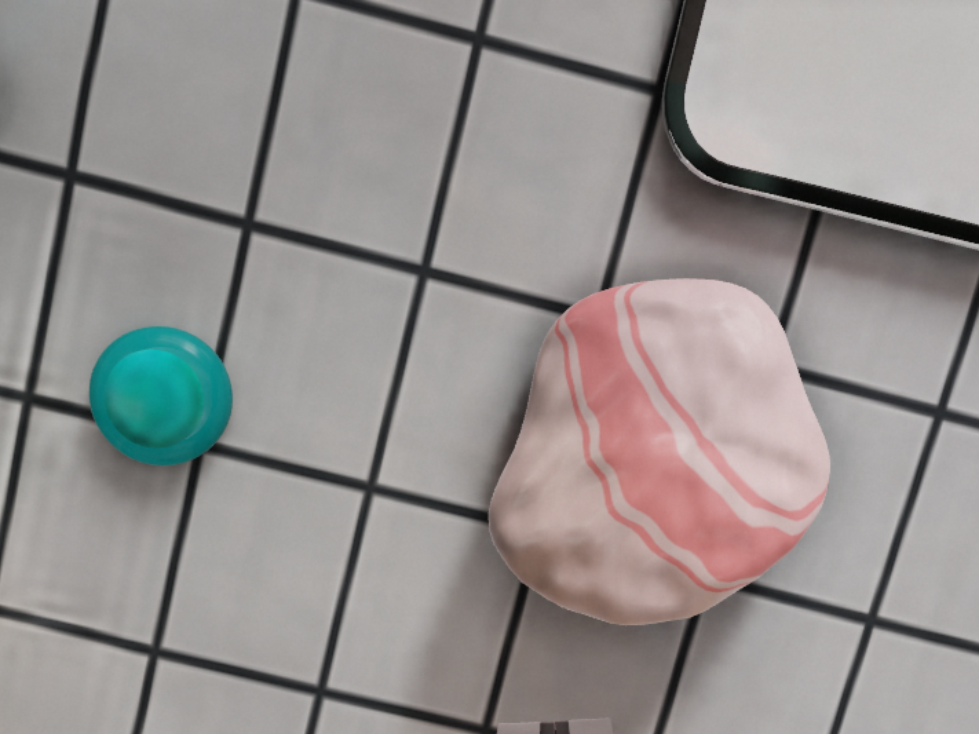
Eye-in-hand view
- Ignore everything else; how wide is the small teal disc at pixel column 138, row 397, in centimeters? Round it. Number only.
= 3
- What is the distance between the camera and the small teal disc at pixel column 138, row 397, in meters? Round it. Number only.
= 0.26
